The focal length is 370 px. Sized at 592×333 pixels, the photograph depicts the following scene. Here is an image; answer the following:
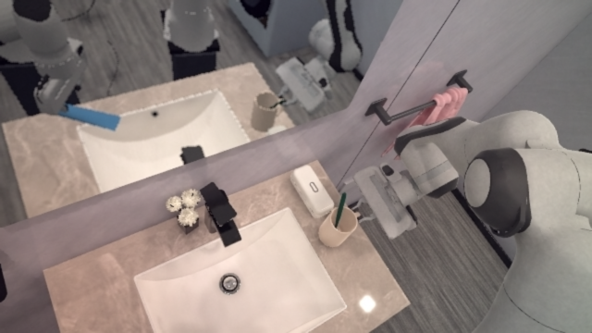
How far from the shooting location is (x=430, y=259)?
199.5 centimetres

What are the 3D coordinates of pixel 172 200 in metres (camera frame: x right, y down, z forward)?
(-0.289, 0.079, 0.868)

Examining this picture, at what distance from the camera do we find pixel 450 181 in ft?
2.81

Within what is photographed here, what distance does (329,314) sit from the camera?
96.3 cm

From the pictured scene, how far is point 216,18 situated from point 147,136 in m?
0.24

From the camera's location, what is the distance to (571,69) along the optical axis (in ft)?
4.95

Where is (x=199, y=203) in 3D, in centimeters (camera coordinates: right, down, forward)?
(-26.0, 9.8, 99.6)

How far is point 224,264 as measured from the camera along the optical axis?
1097 millimetres

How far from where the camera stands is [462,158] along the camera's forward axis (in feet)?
2.16

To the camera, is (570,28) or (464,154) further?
(570,28)

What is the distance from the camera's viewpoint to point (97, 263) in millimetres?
891

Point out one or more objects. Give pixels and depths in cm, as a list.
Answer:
- black faucet lever (216,203): 85.8 cm
- white flowers (186,215): 86.3 cm
- beige cup (332,233): 97.0 cm

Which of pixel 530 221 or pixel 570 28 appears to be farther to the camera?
pixel 570 28

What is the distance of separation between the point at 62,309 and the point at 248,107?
620mm

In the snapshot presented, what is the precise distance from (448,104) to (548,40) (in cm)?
60.6

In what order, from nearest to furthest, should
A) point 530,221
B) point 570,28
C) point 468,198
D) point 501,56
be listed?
point 530,221 < point 468,198 < point 501,56 < point 570,28

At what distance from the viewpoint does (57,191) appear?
0.62 meters

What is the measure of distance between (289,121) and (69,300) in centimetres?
64.0
